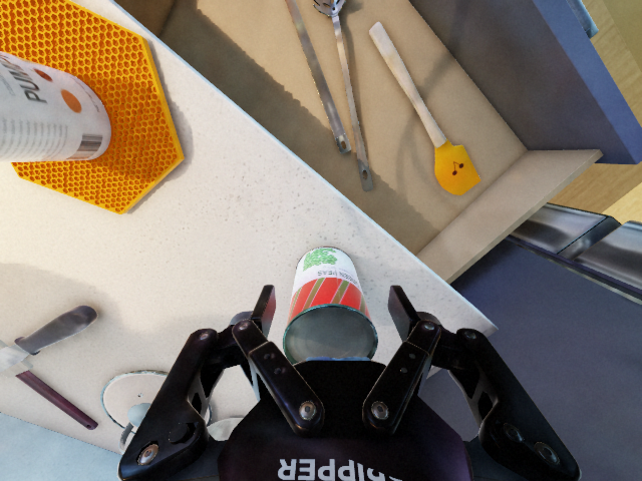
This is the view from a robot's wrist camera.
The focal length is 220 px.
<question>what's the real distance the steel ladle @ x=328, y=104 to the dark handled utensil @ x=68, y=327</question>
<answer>Around 48.4 centimeters.</answer>
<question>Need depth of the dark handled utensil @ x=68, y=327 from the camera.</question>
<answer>27.8 centimeters.</answer>
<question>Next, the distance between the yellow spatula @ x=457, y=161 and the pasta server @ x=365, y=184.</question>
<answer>About 17.1 centimeters.</answer>
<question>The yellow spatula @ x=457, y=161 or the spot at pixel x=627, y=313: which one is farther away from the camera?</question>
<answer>My answer is the yellow spatula @ x=457, y=161.</answer>
